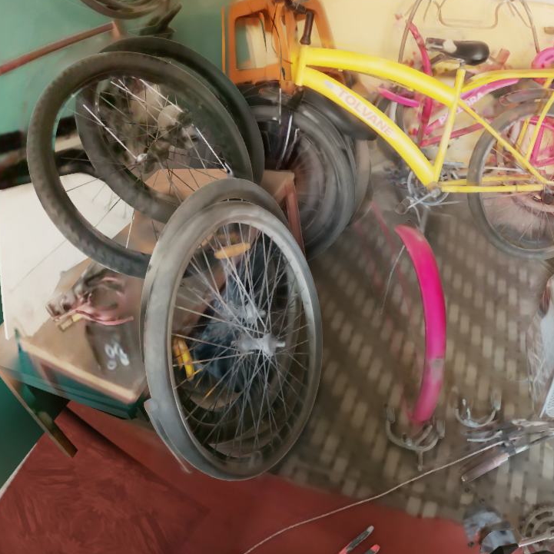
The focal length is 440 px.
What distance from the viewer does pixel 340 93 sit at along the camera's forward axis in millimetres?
1257

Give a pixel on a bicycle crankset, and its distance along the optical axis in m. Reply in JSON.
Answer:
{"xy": [553, 532], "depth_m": 0.694}

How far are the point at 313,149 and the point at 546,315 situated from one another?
2.922ft

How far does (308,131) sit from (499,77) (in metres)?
0.614

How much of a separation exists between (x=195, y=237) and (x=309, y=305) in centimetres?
43.4

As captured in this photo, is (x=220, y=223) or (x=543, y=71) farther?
(x=543, y=71)

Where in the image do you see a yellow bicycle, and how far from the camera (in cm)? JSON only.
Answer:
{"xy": [458, 50], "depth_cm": 111.2}

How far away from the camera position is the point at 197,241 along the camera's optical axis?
0.766m

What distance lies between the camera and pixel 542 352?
777mm

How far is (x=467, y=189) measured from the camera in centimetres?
127.1

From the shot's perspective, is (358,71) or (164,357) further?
(358,71)

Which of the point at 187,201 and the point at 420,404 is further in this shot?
the point at 420,404

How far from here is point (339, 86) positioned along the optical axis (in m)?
1.252

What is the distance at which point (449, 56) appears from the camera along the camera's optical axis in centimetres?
114.0

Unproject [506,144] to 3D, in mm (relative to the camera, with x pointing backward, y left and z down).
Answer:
(-1199, -708, -410)

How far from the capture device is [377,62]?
3.926 feet

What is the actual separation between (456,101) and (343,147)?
0.384 metres

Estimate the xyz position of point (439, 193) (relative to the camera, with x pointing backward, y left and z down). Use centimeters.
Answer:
(-128.0, -49.7, -25.7)

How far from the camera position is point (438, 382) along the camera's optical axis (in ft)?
3.058
